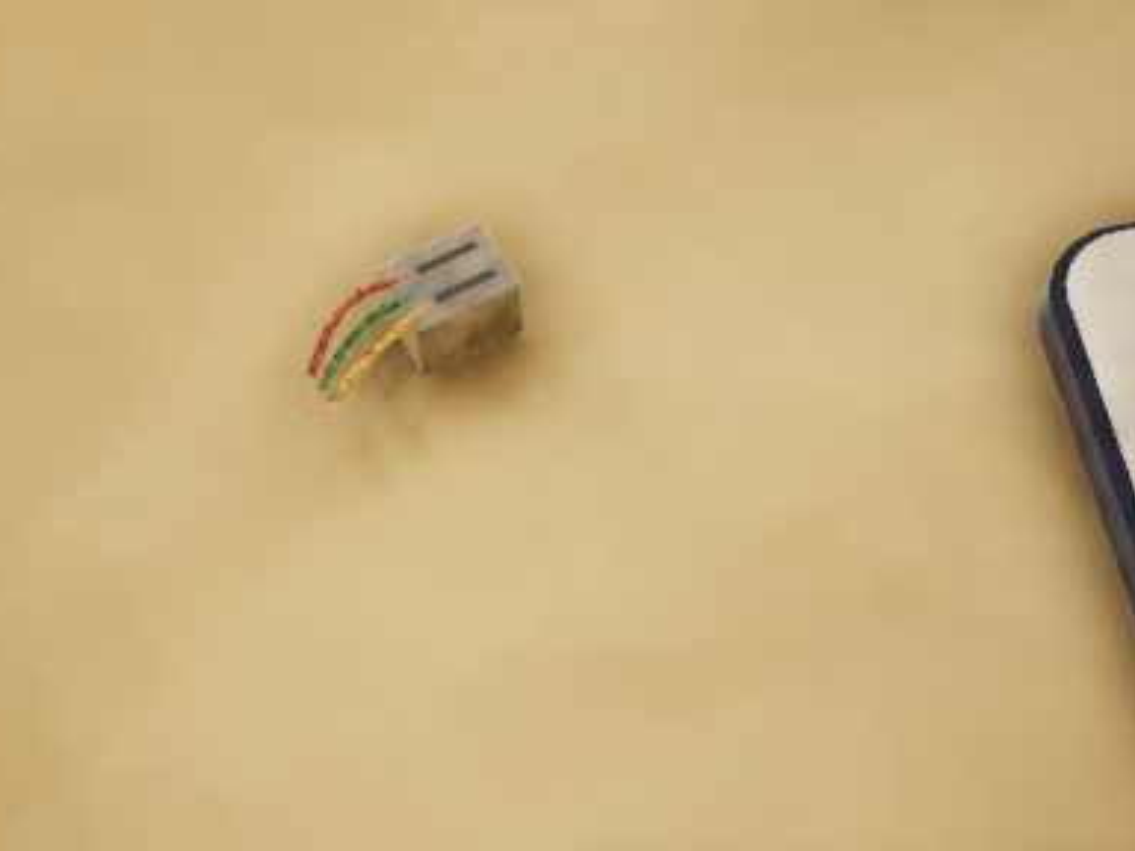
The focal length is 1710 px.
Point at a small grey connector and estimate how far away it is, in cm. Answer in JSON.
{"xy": [424, 291], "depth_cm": 20.3}
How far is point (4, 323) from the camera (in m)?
0.218
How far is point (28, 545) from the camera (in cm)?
20.1
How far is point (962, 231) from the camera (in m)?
0.213
